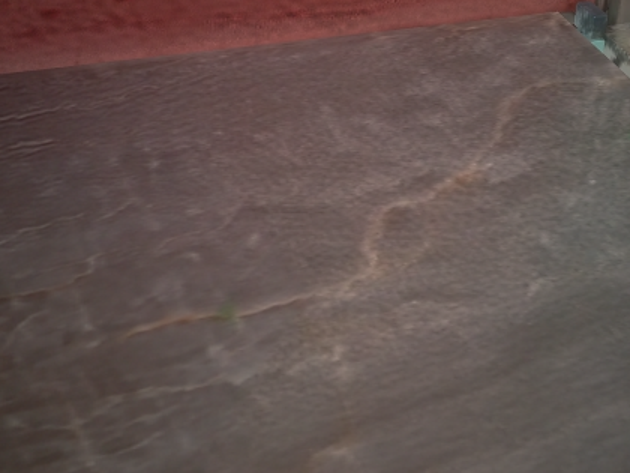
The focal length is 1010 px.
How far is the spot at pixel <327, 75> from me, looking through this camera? around 43.7 cm
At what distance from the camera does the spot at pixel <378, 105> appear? around 41.3 cm
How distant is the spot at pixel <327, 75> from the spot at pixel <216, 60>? around 5.2 cm
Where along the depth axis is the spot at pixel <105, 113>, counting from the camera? around 41.3 cm
